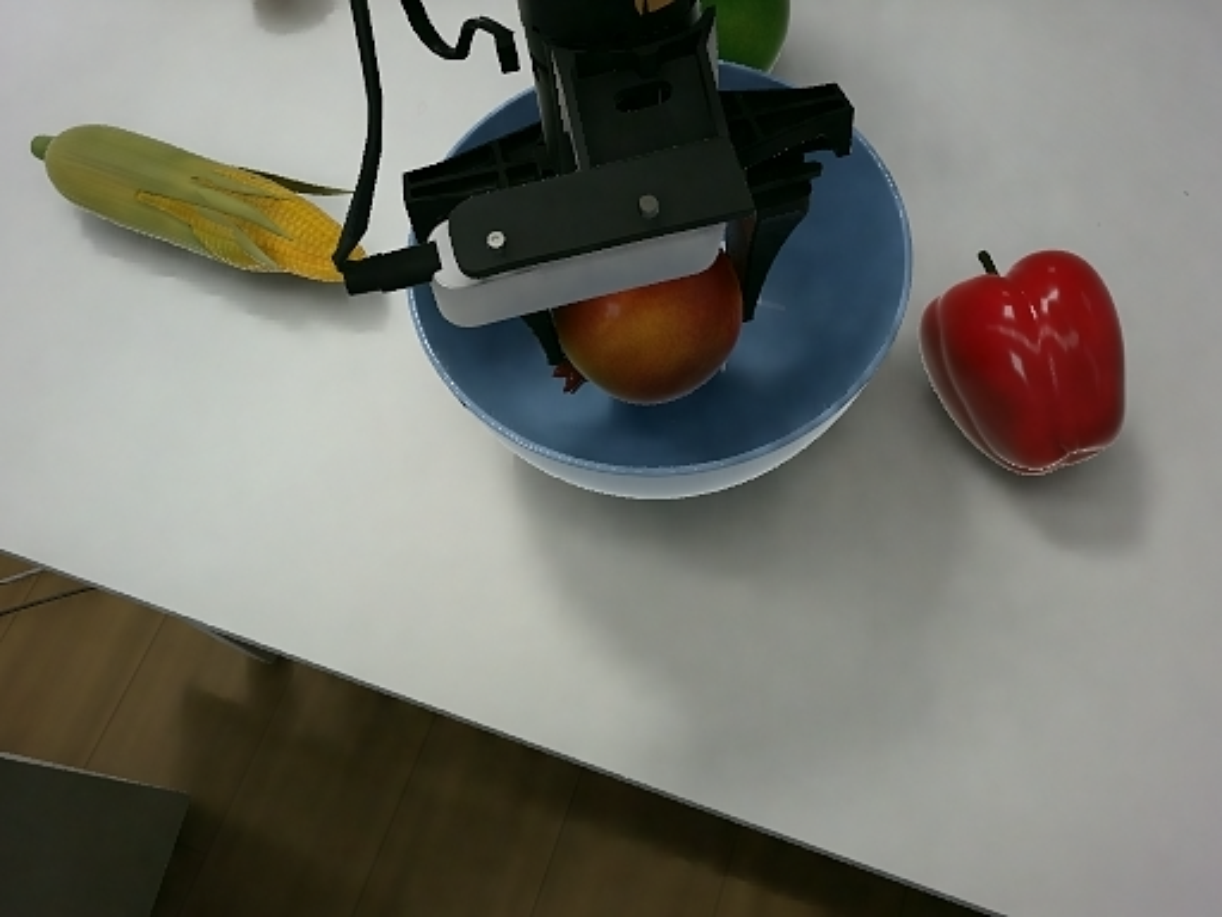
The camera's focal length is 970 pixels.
1. Could you tell me the width of the red bell pepper at x=1010, y=354 in cm?
approximately 8.0 centimetres
2. From this vantage point, how far off is the corn cob at x=215, y=206 in cm?
approximately 47.3 centimetres
